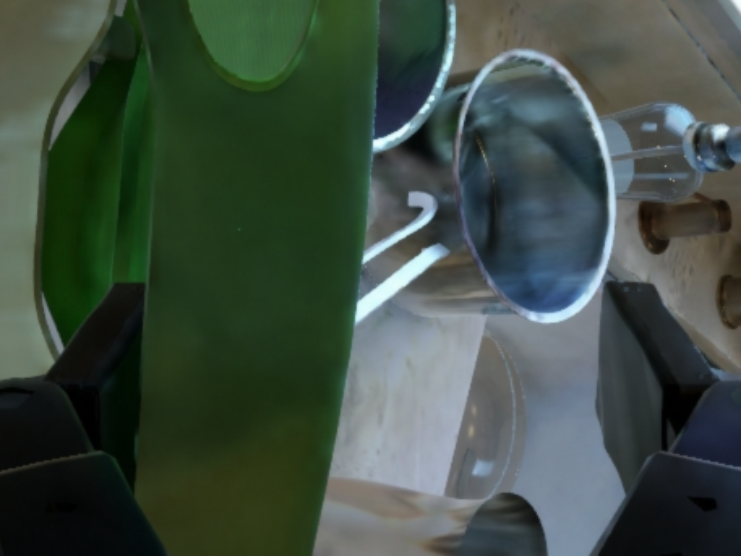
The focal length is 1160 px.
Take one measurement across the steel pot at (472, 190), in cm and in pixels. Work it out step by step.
Actual size: about 15.4 cm
Edge pixels: (484, 66), (486, 315)
Size in the image = sqrt((486 - 484)^2 + (315 - 66)^2) = 249 px
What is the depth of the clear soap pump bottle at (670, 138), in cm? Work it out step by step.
Actual size: about 7.2 cm
Edge pixels: (663, 100), (683, 199)
Size in the image = sqrt((683 - 663)^2 + (199 - 100)^2) = 101 px
Depth = focal length * actual size / size in the image = 1160 * 7.2 / 101 = 82.7 cm
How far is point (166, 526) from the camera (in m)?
0.133
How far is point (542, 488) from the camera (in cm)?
112.9
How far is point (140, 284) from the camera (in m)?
0.155
